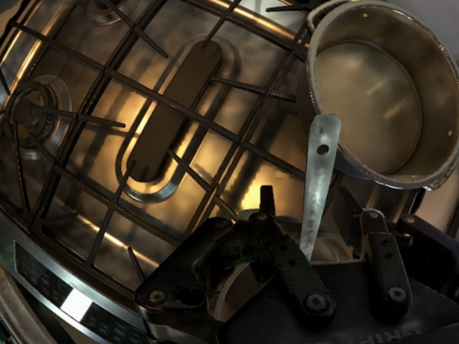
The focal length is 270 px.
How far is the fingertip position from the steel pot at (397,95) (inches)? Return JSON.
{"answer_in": 11.1}
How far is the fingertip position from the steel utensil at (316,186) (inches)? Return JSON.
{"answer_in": 0.7}
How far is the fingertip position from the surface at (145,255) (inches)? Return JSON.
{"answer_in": 12.3}
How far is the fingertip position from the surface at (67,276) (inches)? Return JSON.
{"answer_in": 14.1}
